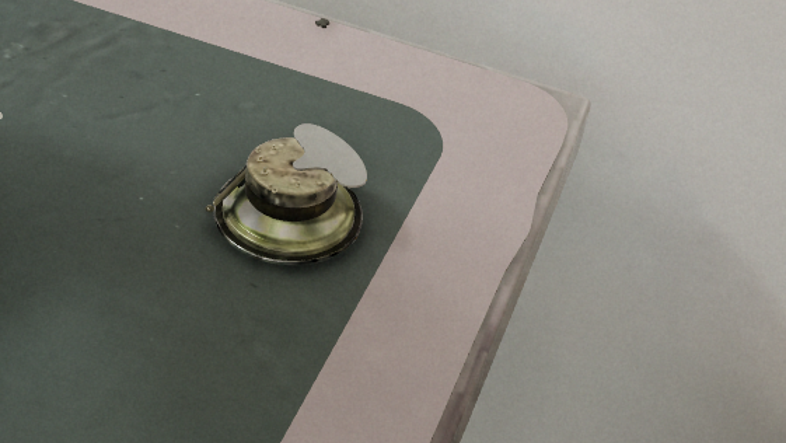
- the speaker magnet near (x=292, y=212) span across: 5.6 centimeters
